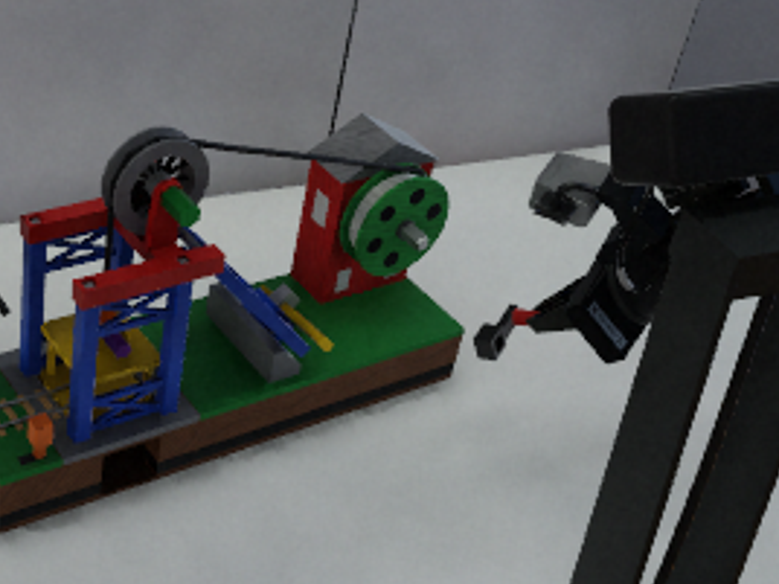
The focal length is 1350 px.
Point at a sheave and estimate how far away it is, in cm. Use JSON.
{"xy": [196, 190], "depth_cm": 85.1}
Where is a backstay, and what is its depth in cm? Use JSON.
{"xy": [277, 318], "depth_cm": 92.2}
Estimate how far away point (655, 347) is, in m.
0.519
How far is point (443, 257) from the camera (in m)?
1.199
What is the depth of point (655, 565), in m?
0.928
